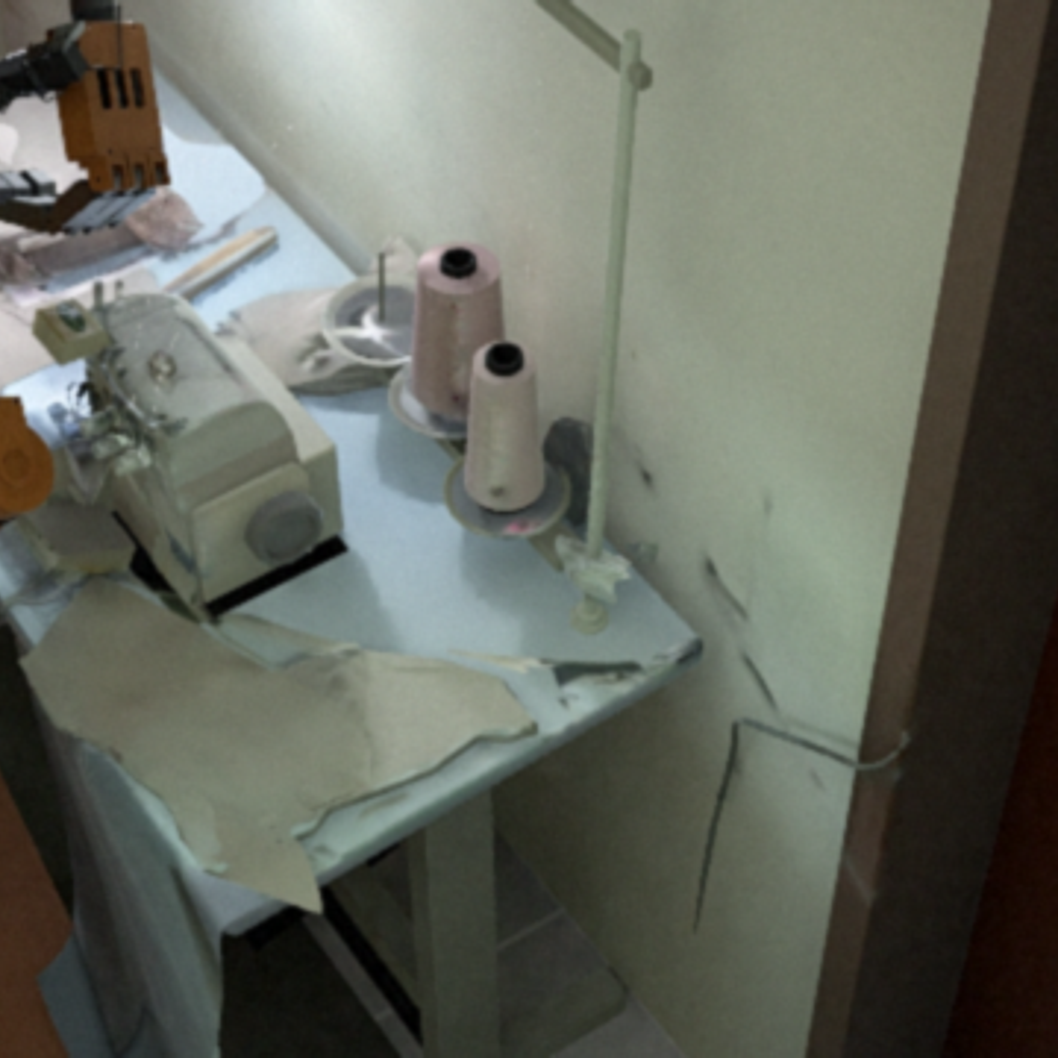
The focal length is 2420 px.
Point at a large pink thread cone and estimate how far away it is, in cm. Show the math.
Location: (442, 310)
Edge pixels: (458, 240), (458, 416)
Apparent span = 416 − 240 = 176 px
Physical span ≈ 17.3 cm
Depth = focal length × physical span ÷ apparent span = 2420 × 17.3 ÷ 176 = 237.9 cm
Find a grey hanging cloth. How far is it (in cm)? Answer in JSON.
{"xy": [110, 821], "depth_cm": 225.6}
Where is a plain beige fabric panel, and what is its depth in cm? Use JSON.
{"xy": [160, 665], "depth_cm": 229.1}
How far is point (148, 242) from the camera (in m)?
2.675
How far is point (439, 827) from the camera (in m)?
2.379
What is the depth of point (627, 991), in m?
2.894
